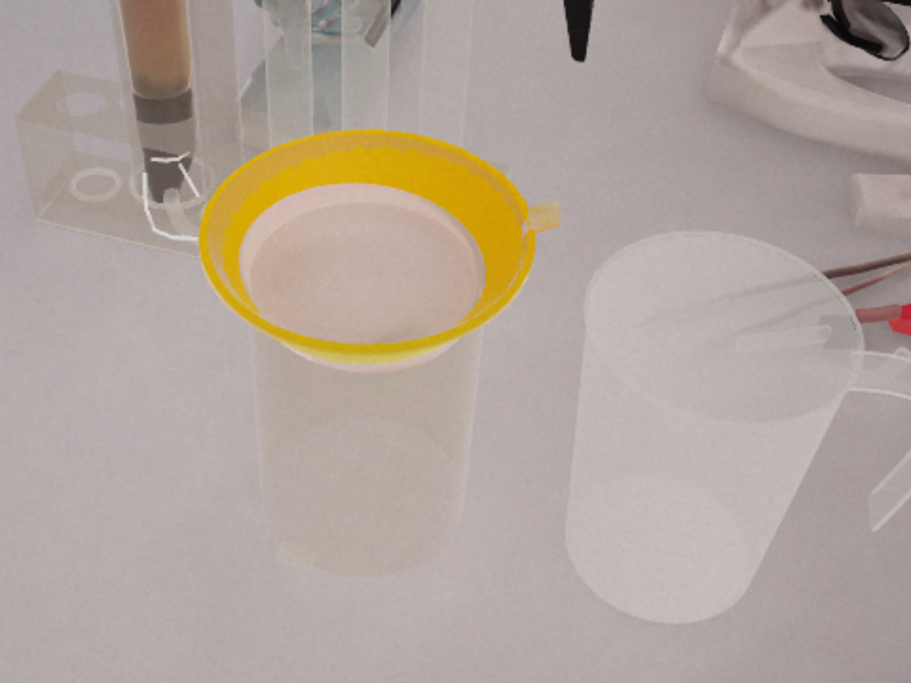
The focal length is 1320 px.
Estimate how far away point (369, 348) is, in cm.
40.7
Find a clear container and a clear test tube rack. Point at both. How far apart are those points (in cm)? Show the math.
Clear container: at (663, 477), depth ≈ 44.1 cm
Clear test tube rack: at (128, 215), depth ≈ 64.0 cm
Difference across the image ≈ 24.9 cm
Depth difference = 64.0 - 44.1 = 19.9 cm
Straight-line distance = √(difference across the image² + depth difference²) = √(24.9² + 19.9²) = 31.9 cm
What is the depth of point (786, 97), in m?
0.732
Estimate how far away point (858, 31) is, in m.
0.723
